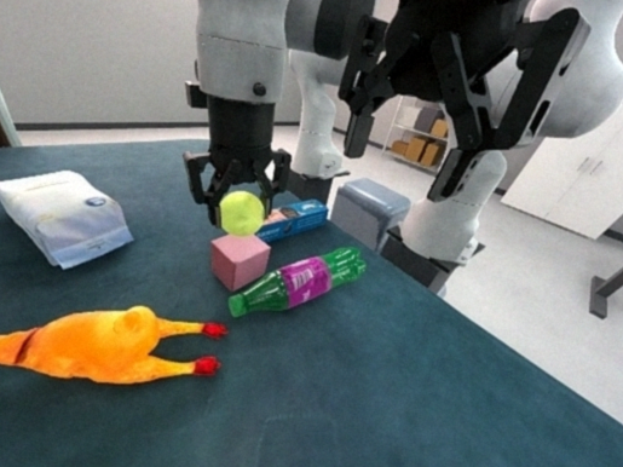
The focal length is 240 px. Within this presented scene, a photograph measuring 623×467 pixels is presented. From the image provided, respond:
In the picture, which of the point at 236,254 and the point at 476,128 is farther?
the point at 236,254

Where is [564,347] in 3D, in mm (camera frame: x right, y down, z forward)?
(1402, 640, 1447)

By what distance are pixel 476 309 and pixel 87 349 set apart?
1850mm

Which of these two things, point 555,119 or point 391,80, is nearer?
point 391,80

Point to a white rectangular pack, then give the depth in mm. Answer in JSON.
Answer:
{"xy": [74, 208], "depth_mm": 366}

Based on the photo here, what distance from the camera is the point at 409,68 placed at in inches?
6.82

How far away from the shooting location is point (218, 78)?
0.224 meters

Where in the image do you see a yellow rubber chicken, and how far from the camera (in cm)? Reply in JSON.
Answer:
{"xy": [105, 344], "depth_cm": 23.1}

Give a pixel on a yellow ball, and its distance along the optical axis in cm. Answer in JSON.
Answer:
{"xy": [240, 214], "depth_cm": 32.3}

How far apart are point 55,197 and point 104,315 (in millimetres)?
275

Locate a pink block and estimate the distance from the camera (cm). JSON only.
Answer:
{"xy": [231, 267], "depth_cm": 35.7}

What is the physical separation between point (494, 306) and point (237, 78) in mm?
1948

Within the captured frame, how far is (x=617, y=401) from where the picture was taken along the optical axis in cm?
123.7

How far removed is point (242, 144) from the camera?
0.264 meters

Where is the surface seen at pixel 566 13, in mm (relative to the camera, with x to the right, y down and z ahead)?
(111, -97, 115)

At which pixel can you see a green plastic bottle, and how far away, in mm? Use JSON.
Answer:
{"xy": [288, 293], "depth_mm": 349}

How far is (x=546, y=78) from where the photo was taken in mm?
124

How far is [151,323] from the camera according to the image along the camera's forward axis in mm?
255

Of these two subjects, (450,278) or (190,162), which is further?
(450,278)

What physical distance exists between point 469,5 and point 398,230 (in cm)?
53.8

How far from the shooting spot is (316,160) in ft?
2.750

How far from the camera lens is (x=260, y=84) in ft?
0.762
